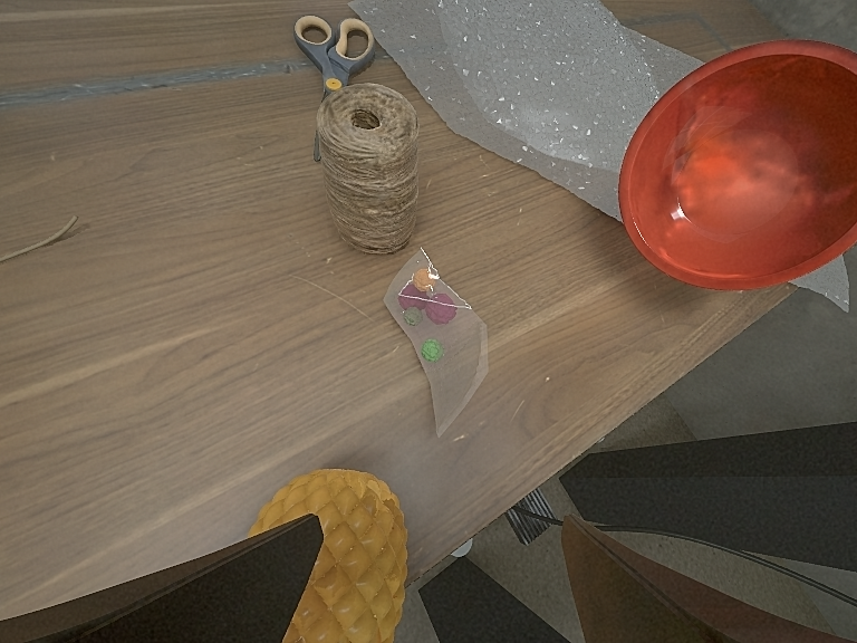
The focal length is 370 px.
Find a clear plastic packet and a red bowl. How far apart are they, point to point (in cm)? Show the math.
Clear plastic packet: at (427, 313), depth ≈ 26.5 cm
Red bowl: at (768, 138), depth ≈ 28.9 cm
Difference in the image plane ≈ 29.8 cm
Depth difference = 28.9 - 26.5 = 2.4 cm
Distance = sqrt(difference in the image plane^2 + depth difference^2) = sqrt(29.8^2 + 2.4^2) = 29.9 cm
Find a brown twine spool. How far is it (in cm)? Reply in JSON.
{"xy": [365, 136], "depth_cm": 22.6}
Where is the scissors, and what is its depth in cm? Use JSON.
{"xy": [325, 60], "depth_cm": 37.7}
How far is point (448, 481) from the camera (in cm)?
26.4
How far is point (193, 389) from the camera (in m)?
0.246
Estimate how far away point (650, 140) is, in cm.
29.5
